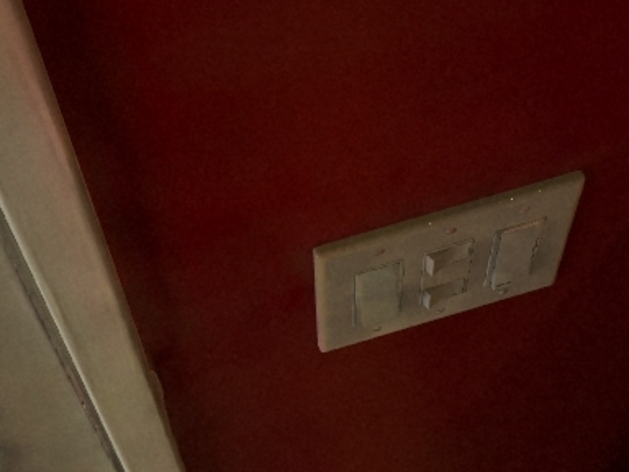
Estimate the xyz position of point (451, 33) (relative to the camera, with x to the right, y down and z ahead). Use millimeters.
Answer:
(65, -98, 512)

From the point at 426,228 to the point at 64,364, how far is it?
241mm

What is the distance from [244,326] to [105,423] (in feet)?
0.376

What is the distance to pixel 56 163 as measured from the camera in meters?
0.468

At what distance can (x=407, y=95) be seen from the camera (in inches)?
21.21

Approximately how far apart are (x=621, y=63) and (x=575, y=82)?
0.026 metres

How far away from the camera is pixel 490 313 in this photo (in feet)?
2.514

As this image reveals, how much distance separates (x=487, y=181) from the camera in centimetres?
62.6

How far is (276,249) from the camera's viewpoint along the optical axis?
2.012 ft

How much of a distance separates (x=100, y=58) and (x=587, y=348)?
54.9 centimetres

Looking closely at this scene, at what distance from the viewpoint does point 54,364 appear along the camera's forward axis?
641mm

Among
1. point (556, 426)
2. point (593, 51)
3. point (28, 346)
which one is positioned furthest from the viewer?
point (556, 426)

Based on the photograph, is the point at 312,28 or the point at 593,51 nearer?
the point at 312,28

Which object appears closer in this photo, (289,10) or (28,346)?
(289,10)

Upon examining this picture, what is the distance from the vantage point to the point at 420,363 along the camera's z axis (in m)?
0.796

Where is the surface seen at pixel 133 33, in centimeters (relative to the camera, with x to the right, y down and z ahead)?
(-7.8, -8.7, 44.4)

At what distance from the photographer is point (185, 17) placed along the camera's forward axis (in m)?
0.447

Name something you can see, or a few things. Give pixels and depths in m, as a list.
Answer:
- switch plate (330, 266): 0.629 m
- light switch (521, 243): 0.676 m
